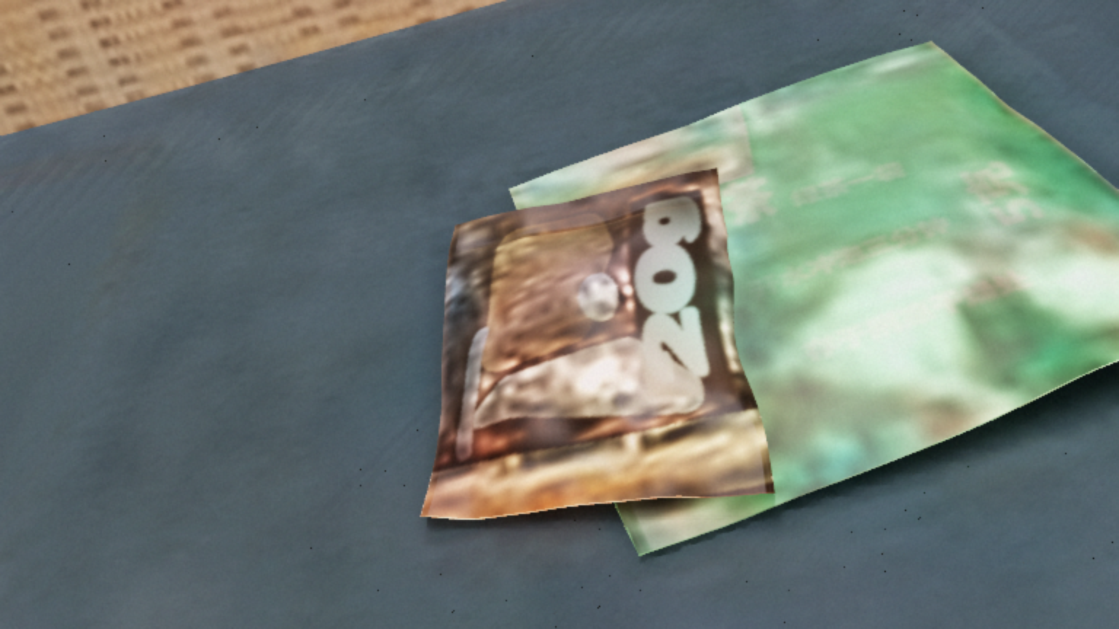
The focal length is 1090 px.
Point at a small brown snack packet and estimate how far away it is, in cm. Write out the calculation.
Pixel: (612, 326)
Endpoints: (441, 357), (734, 331)
Size in pixels = √((734 - 441)² + (357 - 331)²) = 294 px
True size ≈ 4.8 cm
Distance from the camera = focal length × true size / size in pixels = 1090 × 4.8 / 294 = 17.8 cm
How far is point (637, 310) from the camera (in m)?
0.169
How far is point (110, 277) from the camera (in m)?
0.227
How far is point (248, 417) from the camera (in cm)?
18.2
